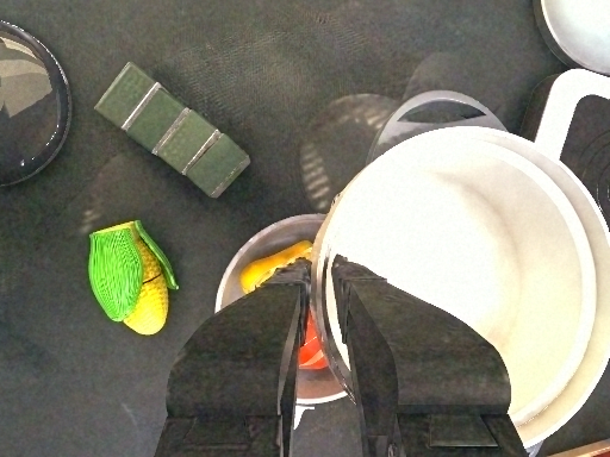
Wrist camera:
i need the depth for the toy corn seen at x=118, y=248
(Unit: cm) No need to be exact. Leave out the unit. 25
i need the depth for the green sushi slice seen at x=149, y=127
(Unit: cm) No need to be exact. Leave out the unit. 25
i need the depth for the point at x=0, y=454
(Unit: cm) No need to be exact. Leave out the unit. 29
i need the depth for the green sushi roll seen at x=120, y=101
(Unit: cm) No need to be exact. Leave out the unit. 25
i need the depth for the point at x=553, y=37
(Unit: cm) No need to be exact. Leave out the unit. 30
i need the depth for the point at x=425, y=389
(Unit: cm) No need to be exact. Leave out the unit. 7
